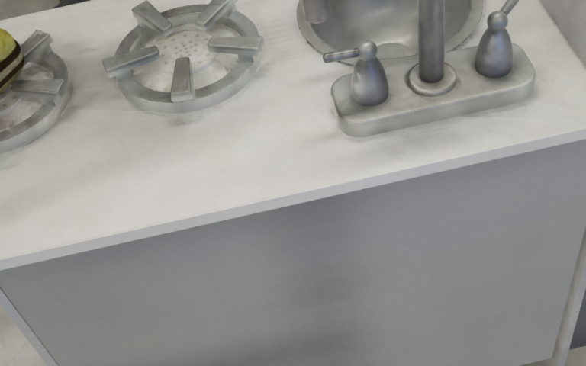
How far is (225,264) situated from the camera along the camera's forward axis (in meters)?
0.639

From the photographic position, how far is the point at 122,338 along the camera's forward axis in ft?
2.269

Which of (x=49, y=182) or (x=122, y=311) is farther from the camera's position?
(x=122, y=311)

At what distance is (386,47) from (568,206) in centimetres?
23.0

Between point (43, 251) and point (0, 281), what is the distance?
0.185 ft

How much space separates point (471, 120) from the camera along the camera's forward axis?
604 mm

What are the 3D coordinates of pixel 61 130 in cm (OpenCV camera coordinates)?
(-19.3, -4.4, 65.5)

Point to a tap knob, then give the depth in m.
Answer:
(499,43), 0.587 m

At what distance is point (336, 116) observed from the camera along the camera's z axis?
2.025 ft

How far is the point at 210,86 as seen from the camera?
2.130 feet

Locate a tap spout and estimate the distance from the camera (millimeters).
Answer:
(432, 62), 588 millimeters

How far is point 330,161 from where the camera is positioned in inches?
23.40

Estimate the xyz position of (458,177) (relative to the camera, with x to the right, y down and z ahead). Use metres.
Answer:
(0.129, -0.004, 0.610)

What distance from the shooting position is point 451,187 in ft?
2.030

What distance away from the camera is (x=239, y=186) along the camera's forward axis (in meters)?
0.590

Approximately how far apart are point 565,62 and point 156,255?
362 millimetres

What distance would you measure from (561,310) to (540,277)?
0.263 feet

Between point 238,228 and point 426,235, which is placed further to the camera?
point 426,235
